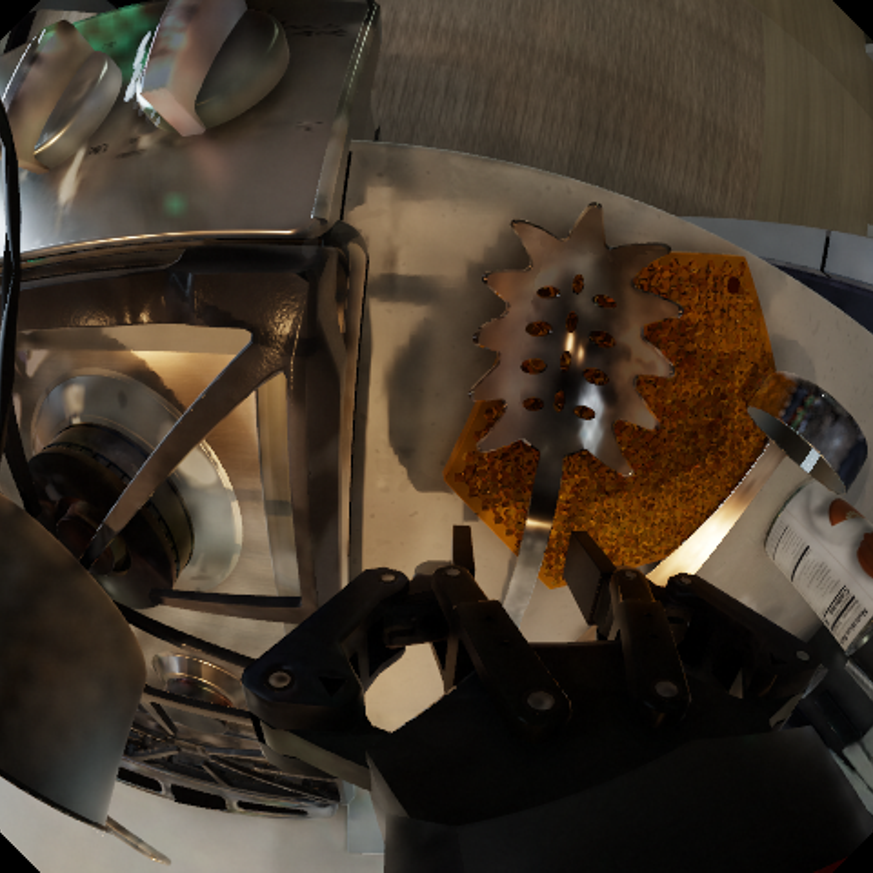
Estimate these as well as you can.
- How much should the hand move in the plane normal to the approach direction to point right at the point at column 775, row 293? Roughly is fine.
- Go 14 centimeters right and 12 centimeters up.
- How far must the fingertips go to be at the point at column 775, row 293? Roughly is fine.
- 18 centimeters.
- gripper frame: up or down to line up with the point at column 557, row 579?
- Move the gripper down.
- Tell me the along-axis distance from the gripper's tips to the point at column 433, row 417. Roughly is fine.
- 1 centimeter.
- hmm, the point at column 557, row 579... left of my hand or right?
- Right.
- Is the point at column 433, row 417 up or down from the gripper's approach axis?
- Shift up.
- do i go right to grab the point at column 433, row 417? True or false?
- False.
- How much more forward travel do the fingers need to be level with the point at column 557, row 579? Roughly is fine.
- 4 centimeters.
